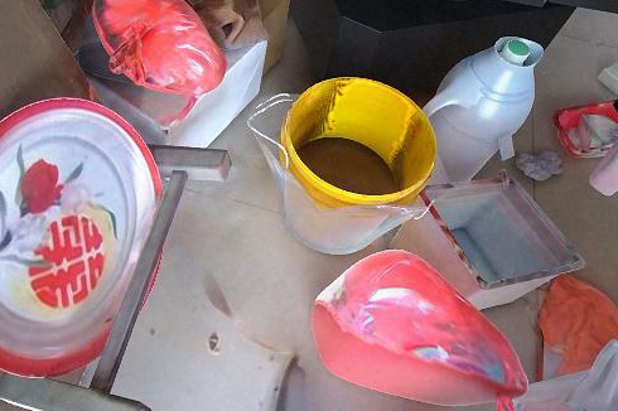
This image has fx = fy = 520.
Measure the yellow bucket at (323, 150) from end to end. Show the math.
Actual size: about 29.5 cm
Endpoints: (276, 186), (432, 128)
Size in the image = sqrt((432 - 276)^2 + (186 - 128)^2) = 166 px
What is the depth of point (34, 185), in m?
0.73
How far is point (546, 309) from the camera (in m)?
1.02
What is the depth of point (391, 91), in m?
0.97
